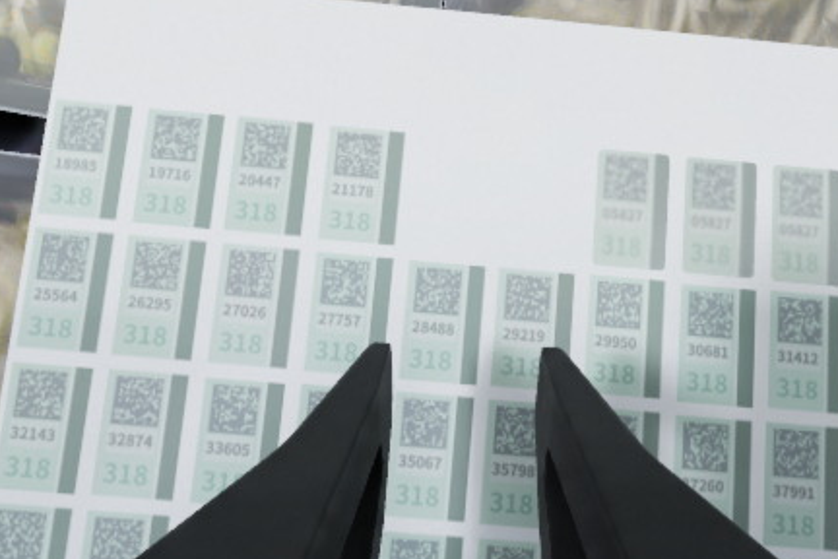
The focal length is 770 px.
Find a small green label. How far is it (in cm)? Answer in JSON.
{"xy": [644, 183], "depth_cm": 16.6}
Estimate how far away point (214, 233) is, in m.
0.161
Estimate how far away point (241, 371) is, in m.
0.157
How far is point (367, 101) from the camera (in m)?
0.167
